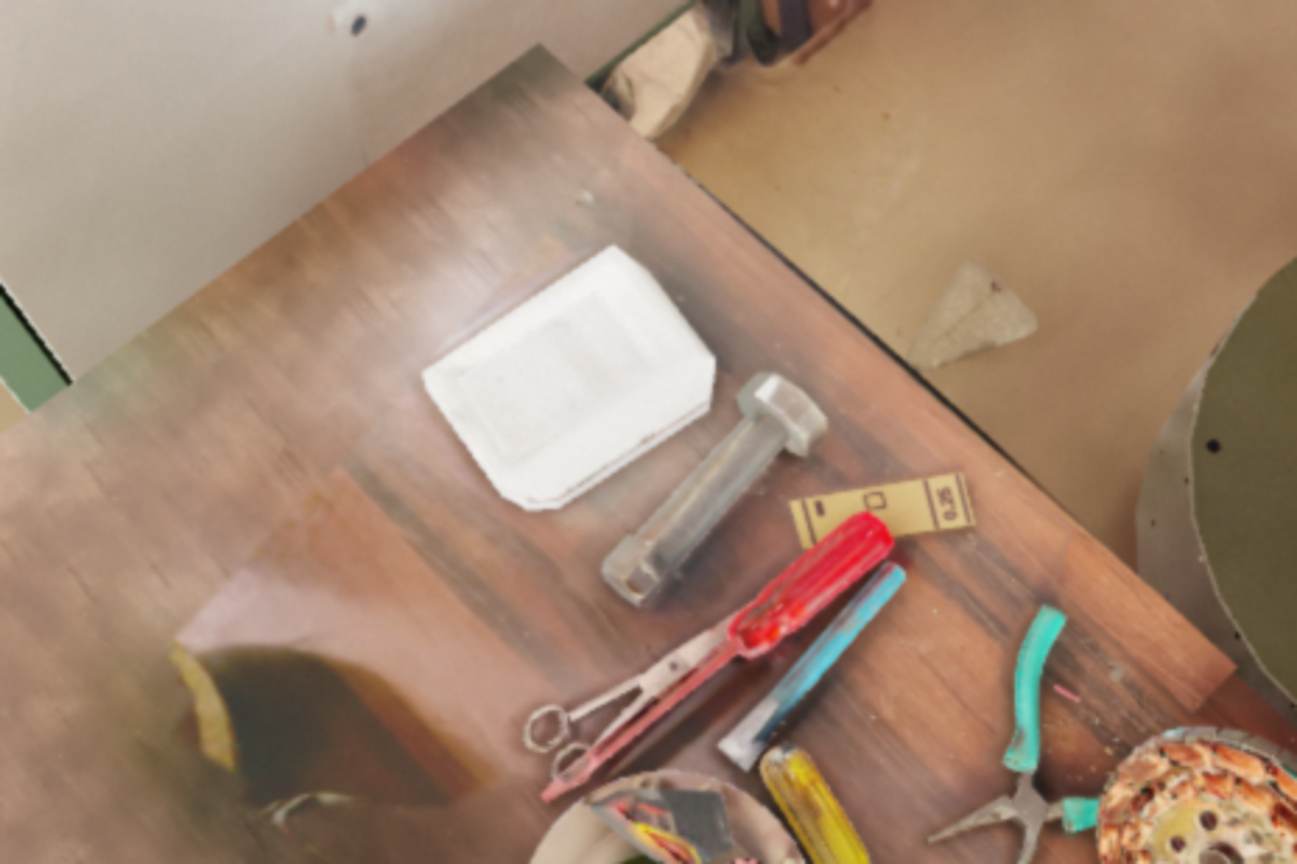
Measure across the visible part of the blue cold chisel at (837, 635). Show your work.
Actual size ≈ 14.1 cm
Endpoints: (732, 758), (898, 565)
Size in pixels = sqrt((898 - 732)^2 + (758 - 565)^2) = 255 px
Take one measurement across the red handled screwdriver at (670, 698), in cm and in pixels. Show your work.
Actual size ≈ 23.3 cm
Endpoints: (545, 802), (883, 523)
Size in pixels = sqrt((883 - 545)^2 + (802 - 523)^2) = 438 px
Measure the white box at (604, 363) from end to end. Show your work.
Actual size ≈ 14.6 cm
Endpoints: (472, 452), (681, 313)
Size in pixels = sqrt((681 - 472)^2 + (452 - 313)^2) = 251 px
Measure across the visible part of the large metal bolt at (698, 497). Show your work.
Actual size ≈ 14.9 cm
Endpoints: (612, 584), (804, 391)
Size in pixels = sqrt((804 - 612)^2 + (584 - 391)^2) = 272 px
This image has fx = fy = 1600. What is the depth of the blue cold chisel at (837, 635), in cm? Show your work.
Distance = focal length * actual size / size in pixels = 1600 * 14.1 / 255 = 88.5 cm
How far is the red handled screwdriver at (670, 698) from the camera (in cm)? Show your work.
Distance = focal length * actual size / size in pixels = 1600 * 23.3 / 438 = 85.1 cm
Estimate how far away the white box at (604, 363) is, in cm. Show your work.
Distance = focal length * actual size / size in pixels = 1600 * 14.6 / 251 = 93.1 cm
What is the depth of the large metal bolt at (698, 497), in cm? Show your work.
Distance = focal length * actual size / size in pixels = 1600 * 14.9 / 272 = 87.6 cm
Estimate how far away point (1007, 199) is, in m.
1.89
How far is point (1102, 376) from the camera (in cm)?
180.2
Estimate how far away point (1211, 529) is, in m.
1.35
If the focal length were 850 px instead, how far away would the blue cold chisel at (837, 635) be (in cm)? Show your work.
Distance = focal length * actual size / size in pixels = 850 * 14.1 / 255 = 47.0 cm
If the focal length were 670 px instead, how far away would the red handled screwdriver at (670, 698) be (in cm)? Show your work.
Distance = focal length * actual size / size in pixels = 670 * 23.3 / 438 = 35.6 cm
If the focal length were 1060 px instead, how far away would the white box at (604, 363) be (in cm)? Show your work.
Distance = focal length * actual size / size in pixels = 1060 * 14.6 / 251 = 61.7 cm
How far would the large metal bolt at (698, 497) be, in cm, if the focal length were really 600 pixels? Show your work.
Distance = focal length * actual size / size in pixels = 600 * 14.9 / 272 = 32.9 cm
